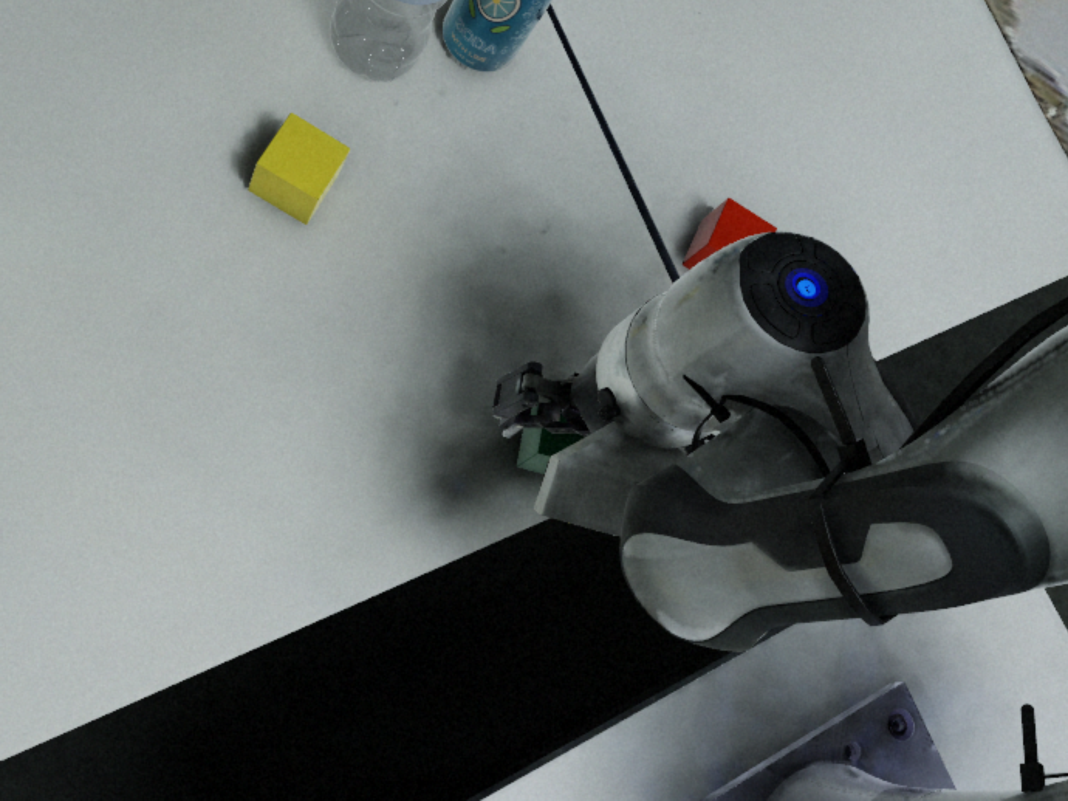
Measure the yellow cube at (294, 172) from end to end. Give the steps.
Physical span ≈ 6.8 cm
Opposite edges: (274, 206), (321, 130)
Span in the image = √((321 - 274)² + (206 - 130)²) = 89 px
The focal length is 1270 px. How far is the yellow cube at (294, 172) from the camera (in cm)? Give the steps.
Depth = focal length · physical span / span in the image = 1270 · 6.8 / 89 = 97.0 cm
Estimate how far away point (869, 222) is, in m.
1.153
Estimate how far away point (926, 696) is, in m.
1.015
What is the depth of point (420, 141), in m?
1.004
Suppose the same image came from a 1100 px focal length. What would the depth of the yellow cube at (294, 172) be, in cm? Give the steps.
Depth = focal length · physical span / span in the image = 1100 · 6.8 / 89 = 84.0 cm
